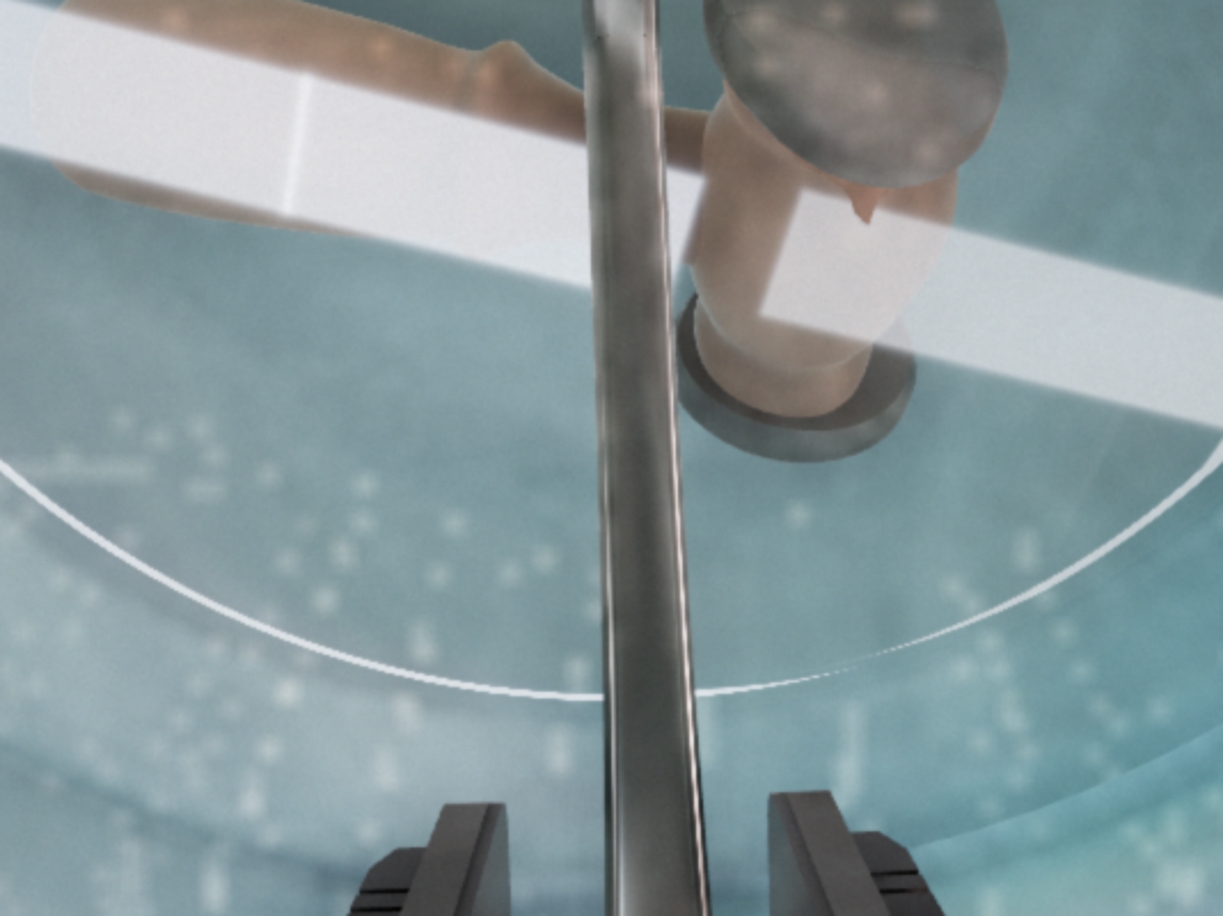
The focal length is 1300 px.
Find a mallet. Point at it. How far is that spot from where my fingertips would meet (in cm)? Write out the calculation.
Where the fingertips would meet: pixel (641, 901), depth ≈ 14.5 cm
Mallet: pixel (800, 99), depth ≈ 13.9 cm
Ahead = object depth − fingertip depth = 13.9 − 14.5 = -0.6 cm
Right of the fingertips ≈ 1.7 cm
Down from the fingertips ≈ -8.8 cm
Straight-line distance = √(ahead² + right² + down²) = √((-0.6)² + 1.7² + (-8.8)²) = 9.0 cm
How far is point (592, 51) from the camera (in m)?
0.14
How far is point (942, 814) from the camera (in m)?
0.17
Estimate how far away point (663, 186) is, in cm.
14.3
